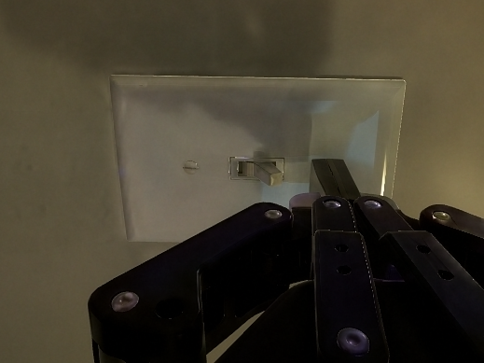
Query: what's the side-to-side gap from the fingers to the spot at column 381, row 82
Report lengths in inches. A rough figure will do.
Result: 1 in to the right
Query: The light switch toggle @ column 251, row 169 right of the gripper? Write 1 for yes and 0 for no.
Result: 0
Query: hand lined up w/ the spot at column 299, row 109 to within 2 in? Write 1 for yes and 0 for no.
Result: 1
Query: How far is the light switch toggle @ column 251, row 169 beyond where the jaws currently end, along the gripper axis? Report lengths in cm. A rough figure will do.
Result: 2 cm
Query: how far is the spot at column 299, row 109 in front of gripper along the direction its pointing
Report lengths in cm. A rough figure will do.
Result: 2 cm
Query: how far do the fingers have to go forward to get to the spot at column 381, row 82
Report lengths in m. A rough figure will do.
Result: 0.02 m
